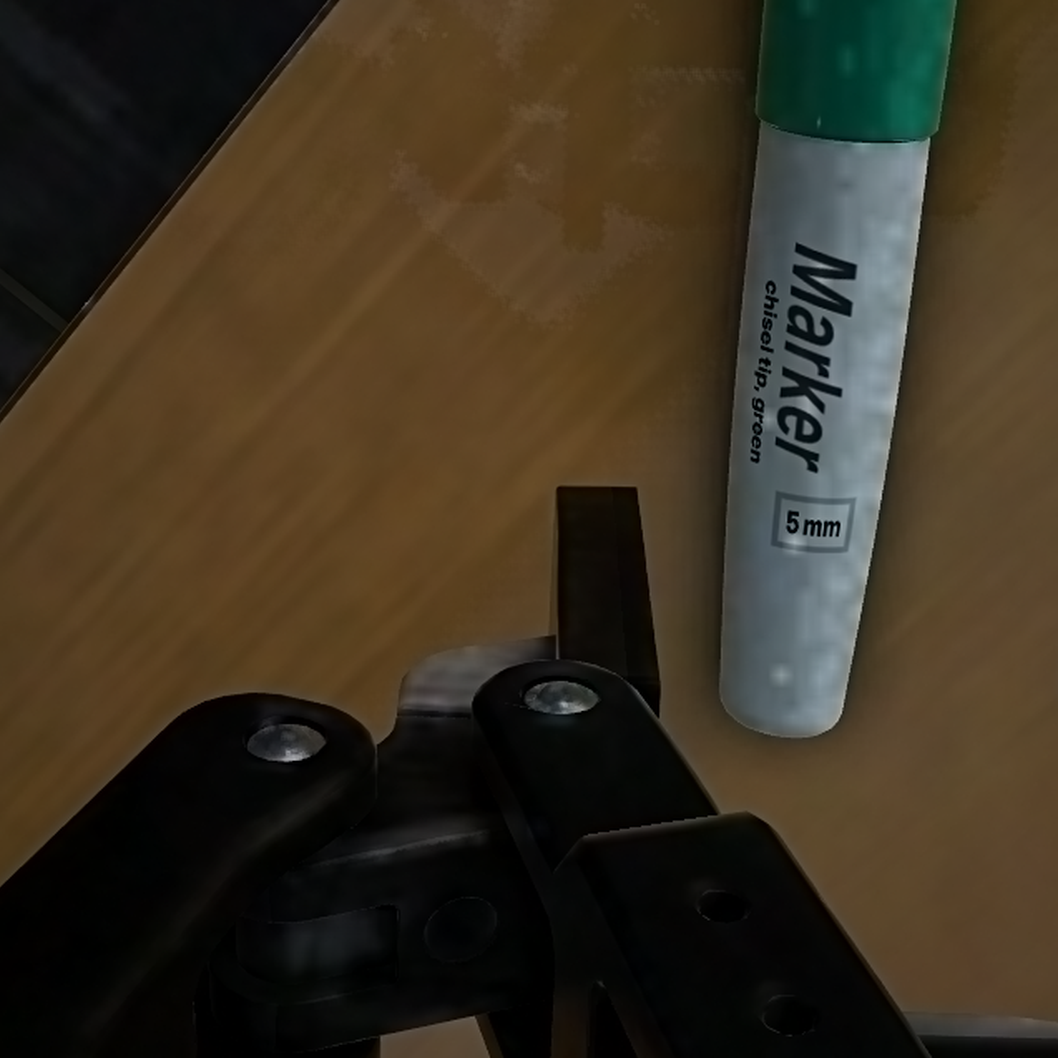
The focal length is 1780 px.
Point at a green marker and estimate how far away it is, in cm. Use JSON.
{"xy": [857, 201], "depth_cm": 21.6}
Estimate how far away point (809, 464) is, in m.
0.23
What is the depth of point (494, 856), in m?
0.12
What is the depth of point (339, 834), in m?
0.11
